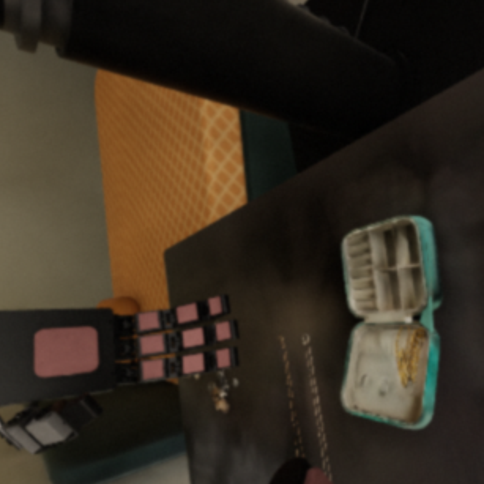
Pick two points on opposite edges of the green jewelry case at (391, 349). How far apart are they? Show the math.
Physical span ≈ 19.4 cm
Edge pixels: (391, 219), (391, 424)
Span in the image = 424 - 219 = 205 px
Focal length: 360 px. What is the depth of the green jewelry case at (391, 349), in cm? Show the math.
Distance = focal length * physical span / span in the image = 360 * 19.4 / 205 = 34.1 cm
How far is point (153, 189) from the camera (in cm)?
173.5
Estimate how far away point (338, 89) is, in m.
0.61
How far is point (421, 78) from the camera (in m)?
0.69
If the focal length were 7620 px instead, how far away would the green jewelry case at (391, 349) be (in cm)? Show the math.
Distance = focal length * physical span / span in the image = 7620 * 19.4 / 205 = 721.1 cm
